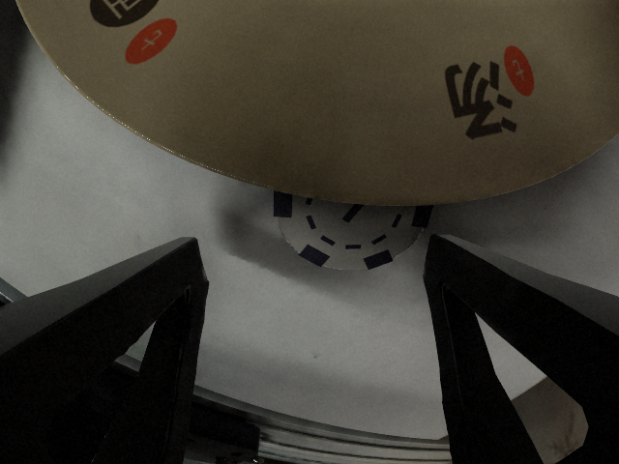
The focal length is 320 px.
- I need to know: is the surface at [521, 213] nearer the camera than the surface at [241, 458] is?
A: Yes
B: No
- A
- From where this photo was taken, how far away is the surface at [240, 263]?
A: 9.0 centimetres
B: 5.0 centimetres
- A
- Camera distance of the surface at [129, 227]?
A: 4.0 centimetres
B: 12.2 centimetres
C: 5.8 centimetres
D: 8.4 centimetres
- D
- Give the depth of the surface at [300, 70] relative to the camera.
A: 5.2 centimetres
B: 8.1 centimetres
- A
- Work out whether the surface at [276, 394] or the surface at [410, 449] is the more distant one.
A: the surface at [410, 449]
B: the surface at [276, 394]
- A
